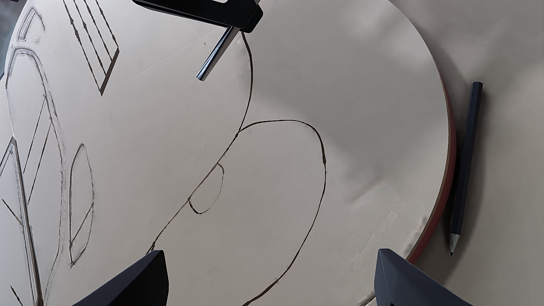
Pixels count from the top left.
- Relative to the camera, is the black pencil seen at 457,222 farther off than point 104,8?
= No.
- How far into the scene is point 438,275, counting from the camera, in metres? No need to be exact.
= 0.25
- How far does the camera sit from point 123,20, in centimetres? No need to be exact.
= 51
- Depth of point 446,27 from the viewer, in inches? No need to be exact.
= 11
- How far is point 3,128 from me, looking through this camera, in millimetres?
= 733
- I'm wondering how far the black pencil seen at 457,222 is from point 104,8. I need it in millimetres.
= 516
